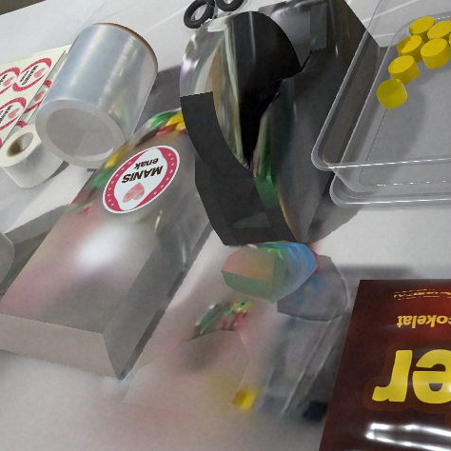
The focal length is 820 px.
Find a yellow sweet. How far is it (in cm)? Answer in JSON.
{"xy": [397, 95], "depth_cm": 52.0}
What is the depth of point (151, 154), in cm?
59.4
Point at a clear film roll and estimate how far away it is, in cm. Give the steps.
Pixel: (92, 127)
Edge pixels: (65, 160), (133, 30)
Span in pixels = sqrt((133 - 65)^2 + (160 - 30)^2) = 147 px
Real span ≈ 12.3 cm
Distance = focal length * real span / span in pixels = 820 * 12.3 / 147 = 68.6 cm
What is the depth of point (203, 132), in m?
0.473
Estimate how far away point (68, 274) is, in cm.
55.1
